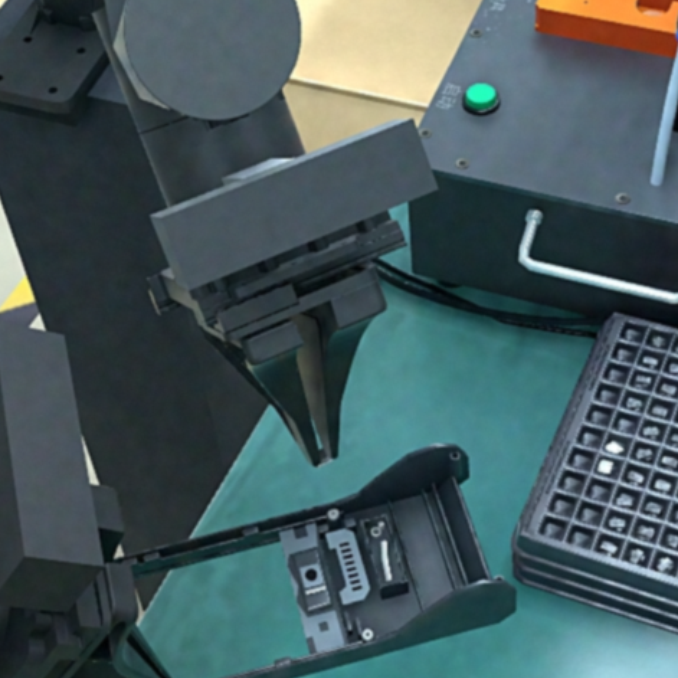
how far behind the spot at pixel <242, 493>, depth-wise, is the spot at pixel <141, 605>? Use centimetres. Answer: 79.8 cm
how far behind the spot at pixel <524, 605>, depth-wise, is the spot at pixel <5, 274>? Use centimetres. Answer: 118.7 cm
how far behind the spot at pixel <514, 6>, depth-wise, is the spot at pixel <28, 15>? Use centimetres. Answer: 16.7 cm
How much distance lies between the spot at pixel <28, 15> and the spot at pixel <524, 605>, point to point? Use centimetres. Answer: 54.8 cm
